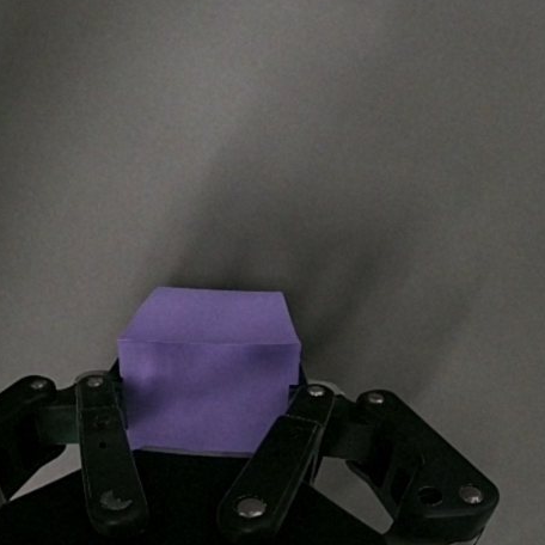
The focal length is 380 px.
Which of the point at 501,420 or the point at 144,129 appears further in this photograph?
the point at 501,420

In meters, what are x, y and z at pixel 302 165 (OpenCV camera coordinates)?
(0.015, -0.050, 0.176)

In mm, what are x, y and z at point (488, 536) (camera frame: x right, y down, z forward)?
(201, 245, 257)

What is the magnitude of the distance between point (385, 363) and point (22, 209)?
0.700 ft

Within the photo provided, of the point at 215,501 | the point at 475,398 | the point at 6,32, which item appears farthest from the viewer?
the point at 475,398

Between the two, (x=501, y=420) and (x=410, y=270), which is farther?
(x=501, y=420)

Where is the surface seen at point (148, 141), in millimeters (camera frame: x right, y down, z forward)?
(-59, -62, 168)

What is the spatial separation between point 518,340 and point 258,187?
18.7cm

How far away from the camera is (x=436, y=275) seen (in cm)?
19.3

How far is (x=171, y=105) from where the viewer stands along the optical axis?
0.165m

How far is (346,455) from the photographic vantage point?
0.112 meters

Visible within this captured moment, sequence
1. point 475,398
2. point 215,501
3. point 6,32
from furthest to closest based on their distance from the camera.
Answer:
point 475,398 > point 6,32 > point 215,501

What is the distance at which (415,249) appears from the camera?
189mm

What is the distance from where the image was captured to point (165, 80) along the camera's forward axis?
0.162 metres

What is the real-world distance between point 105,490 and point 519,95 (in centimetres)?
25.5

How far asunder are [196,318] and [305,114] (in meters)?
0.106

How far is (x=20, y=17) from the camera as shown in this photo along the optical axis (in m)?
0.144

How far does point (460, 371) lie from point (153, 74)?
0.236 metres

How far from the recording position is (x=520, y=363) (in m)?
0.213

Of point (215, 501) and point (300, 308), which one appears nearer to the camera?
point (215, 501)

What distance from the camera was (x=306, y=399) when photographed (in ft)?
0.363

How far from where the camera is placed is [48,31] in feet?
0.488

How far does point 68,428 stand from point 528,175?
25.3cm
